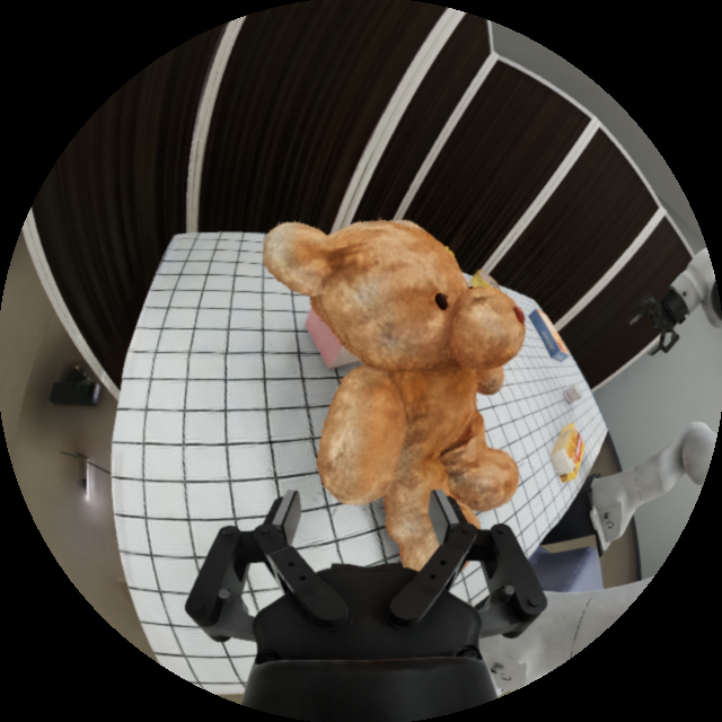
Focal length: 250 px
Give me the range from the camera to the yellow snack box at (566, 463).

That's 36.8 centimeters.

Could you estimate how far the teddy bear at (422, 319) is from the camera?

It's 16.5 centimeters away.

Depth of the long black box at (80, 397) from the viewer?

Around 56.9 centimeters.

